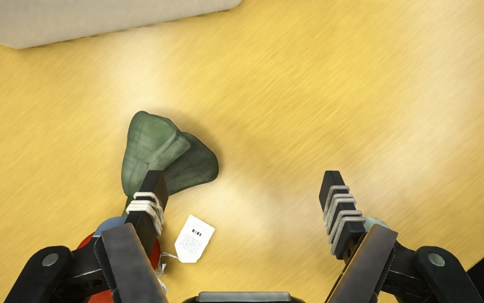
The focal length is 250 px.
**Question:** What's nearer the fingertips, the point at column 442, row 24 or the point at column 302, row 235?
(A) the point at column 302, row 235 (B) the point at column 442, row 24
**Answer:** A

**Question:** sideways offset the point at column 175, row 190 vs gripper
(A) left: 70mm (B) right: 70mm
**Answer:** A

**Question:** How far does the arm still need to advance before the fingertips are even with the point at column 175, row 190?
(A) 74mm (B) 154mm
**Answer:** A

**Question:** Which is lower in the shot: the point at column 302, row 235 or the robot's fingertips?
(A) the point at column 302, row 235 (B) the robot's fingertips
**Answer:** A

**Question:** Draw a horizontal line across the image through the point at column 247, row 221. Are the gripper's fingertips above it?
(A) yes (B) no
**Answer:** A

